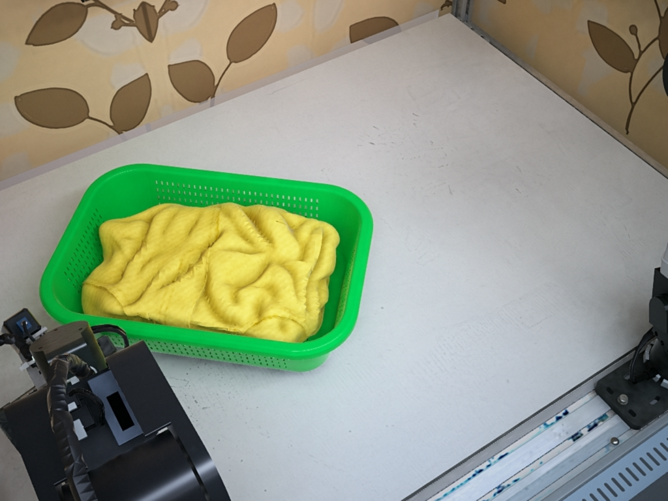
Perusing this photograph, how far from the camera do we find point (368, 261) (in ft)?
3.456

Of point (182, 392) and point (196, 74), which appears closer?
point (182, 392)

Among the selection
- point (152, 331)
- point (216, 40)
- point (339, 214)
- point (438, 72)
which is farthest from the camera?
point (438, 72)

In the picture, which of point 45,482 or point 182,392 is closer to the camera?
point 45,482

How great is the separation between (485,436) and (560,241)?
0.326 meters

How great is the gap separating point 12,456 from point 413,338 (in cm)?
49.1

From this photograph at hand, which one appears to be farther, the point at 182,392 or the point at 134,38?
the point at 134,38

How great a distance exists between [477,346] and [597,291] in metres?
0.188

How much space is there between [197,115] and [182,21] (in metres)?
0.151

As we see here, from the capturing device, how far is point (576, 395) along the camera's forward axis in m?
0.917

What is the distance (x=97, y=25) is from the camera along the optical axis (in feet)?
3.607

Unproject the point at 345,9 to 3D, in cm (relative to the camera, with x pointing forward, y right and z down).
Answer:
(134.0, 2.0, -41.9)

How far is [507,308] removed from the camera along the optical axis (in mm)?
1001

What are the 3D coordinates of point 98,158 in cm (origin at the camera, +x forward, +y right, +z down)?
(118.8, -36.2, -14.2)

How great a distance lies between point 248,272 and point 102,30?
0.454 meters

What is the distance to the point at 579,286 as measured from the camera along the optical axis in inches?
40.30

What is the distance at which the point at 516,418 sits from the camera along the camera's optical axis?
0.900 m

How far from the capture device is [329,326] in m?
0.979

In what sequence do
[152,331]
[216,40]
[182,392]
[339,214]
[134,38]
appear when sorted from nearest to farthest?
1. [152,331]
2. [182,392]
3. [339,214]
4. [134,38]
5. [216,40]

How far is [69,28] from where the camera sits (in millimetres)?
1079

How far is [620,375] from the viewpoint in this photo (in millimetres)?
924

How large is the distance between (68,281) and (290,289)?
0.917ft

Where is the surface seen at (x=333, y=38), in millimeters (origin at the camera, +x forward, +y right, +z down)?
(1369, -2, -376)
